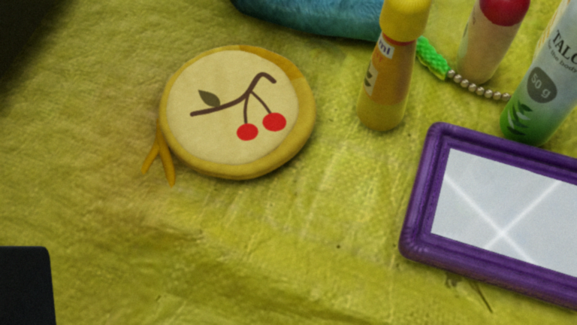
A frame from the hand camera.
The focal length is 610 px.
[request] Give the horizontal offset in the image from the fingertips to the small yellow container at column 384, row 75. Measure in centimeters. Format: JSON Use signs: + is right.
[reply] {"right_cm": 4.8}
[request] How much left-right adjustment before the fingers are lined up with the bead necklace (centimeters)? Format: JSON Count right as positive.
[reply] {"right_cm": 10.9}
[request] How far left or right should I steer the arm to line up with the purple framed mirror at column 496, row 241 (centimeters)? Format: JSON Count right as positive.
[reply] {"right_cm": 11.3}
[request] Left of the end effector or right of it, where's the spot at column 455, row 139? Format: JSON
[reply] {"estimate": "right"}
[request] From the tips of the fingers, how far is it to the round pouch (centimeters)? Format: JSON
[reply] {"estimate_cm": 28.8}
